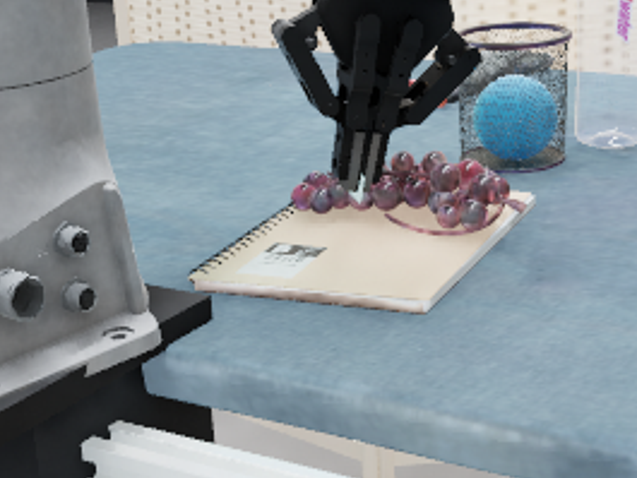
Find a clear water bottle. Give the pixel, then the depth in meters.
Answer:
(599, 85), 1.066 meters

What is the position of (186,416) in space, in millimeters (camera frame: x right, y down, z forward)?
(-75, 102, 816)

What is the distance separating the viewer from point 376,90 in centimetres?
85.2

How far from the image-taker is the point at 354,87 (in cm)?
82.2

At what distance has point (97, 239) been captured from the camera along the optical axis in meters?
0.74

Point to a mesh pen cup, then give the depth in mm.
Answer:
[525,164], 1031 mm

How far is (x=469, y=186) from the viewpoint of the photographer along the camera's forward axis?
2.893ft

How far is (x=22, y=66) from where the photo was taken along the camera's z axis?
70.3 centimetres

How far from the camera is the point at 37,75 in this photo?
70.9 centimetres

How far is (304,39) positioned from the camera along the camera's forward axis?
0.81 metres

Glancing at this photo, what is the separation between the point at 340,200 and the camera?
93.1 cm
